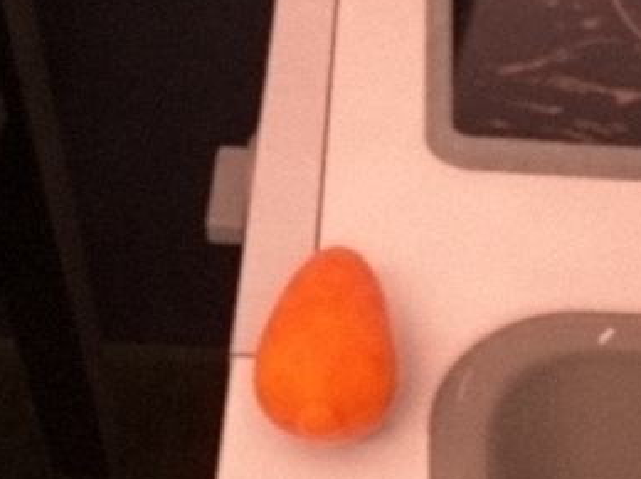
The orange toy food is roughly 30mm across.
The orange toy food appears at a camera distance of 276mm.
